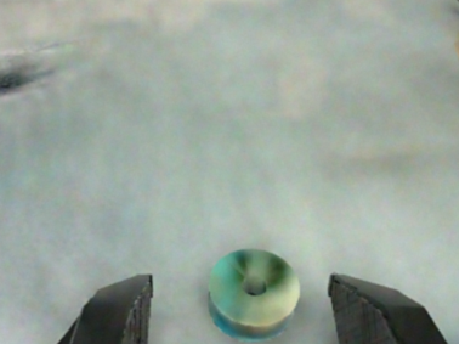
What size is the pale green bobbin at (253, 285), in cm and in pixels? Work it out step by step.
Actual size ≈ 2.2 cm
Edge pixels: (253, 249), (253, 342)
Apparent size = 342 - 249 = 93 px
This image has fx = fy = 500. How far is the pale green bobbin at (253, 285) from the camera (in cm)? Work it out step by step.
Depth = focal length * actual size / apparent size = 500 * 2.2 / 93 = 11.8 cm
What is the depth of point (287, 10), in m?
0.213
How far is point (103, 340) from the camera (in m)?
0.070
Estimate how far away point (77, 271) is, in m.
0.121
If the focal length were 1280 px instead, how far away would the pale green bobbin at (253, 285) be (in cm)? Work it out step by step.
Depth = focal length * actual size / apparent size = 1280 * 2.2 / 93 = 30.3 cm
